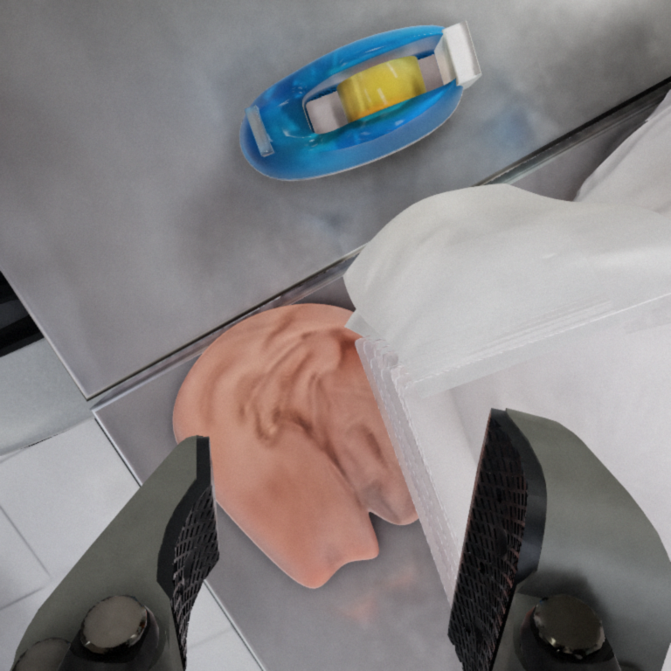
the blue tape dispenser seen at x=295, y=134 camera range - 284 millimeters
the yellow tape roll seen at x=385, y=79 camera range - 264 millimeters
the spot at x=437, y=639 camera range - 398 millimeters
